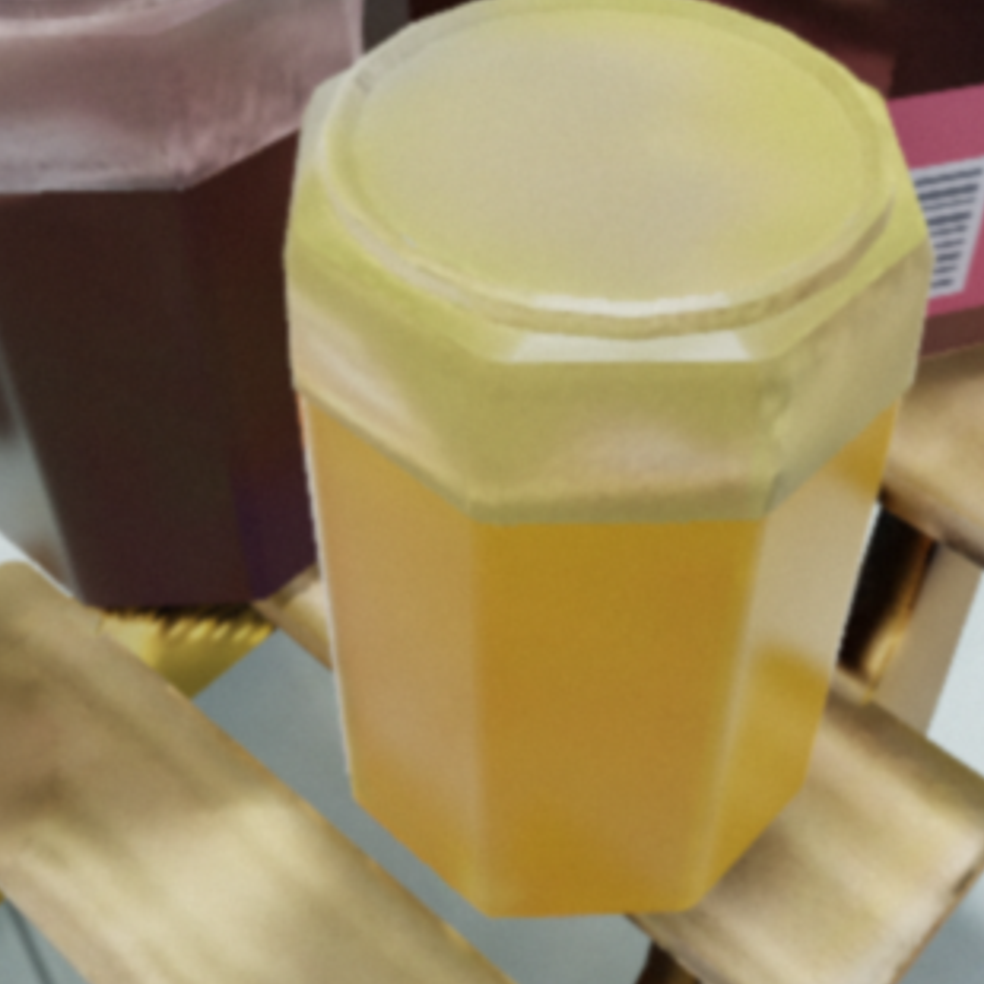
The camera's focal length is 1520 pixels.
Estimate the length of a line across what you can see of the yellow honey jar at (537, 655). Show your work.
Physical span ≈ 6.6 cm
Edge pixels: (333, 655), (837, 657)
Span in pixels = √((837 - 333)² + (657 - 655)²) = 504 px
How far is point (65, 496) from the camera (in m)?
0.225
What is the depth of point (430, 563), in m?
0.164
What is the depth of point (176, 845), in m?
0.276
